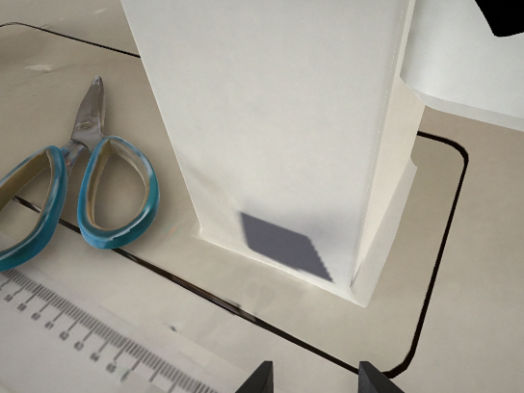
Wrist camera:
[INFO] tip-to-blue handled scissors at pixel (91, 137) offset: Left by 15.3 cm, then up by 7.0 cm, then forward by 15.5 cm.
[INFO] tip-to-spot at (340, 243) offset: Right by 1.1 cm, then up by 3.2 cm, then forward by 3.9 cm.
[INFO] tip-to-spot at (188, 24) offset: Left by 3.7 cm, then up by 10.7 cm, then forward by 1.3 cm.
